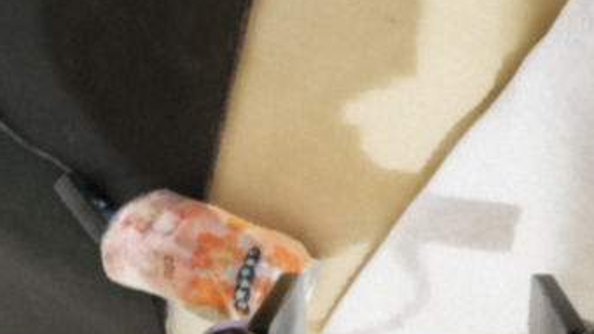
Input: Camera-to-black inline switch @ (91, 201) range? (Unit: m)
Output: about 0.381 m
Input: From where this photo was taken, how far away is the white folded paper towel @ (577, 160)? (Unit: m)
Output: about 0.171 m
Input: Please report the distance between the lens and point (182, 172). (Unit: m)
Output: about 0.351 m
Input: Tell me the distance between the camera and point (140, 172). (Unit: m)
Output: about 0.372 m
